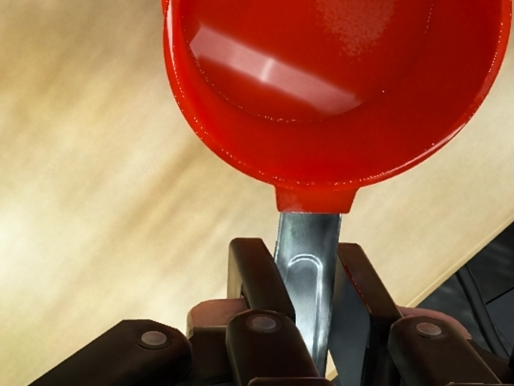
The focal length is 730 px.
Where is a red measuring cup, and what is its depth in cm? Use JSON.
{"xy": [332, 25], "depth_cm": 16.2}
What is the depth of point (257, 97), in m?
0.17
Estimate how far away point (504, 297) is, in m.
1.12
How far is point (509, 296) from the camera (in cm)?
112.1
